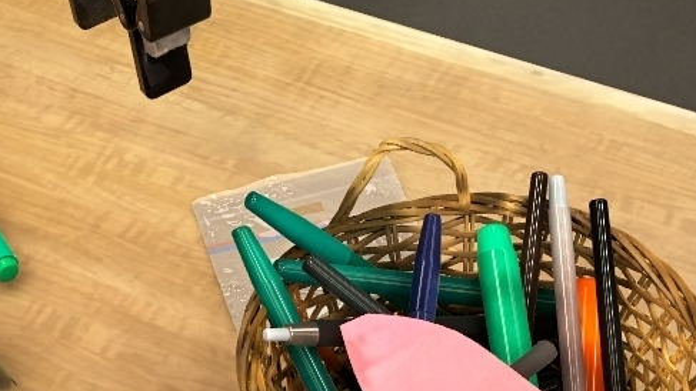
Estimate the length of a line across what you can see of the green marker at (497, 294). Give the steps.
Real size ≈ 1.6 cm
Endpoints: (481, 297), (523, 290)
Size in pixels = √((523 − 481)² + (297 − 290)²) = 43 px
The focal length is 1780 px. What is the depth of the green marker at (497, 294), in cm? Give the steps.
Distance = focal length × real size ÷ size in pixels = 1780 × 1.6 ÷ 43 = 66.2 cm
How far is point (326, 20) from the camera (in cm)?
97.2
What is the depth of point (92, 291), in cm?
82.5
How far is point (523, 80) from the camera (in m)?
0.928
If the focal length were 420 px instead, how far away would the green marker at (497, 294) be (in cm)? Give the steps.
Distance = focal length × real size ÷ size in pixels = 420 × 1.6 ÷ 43 = 15.6 cm
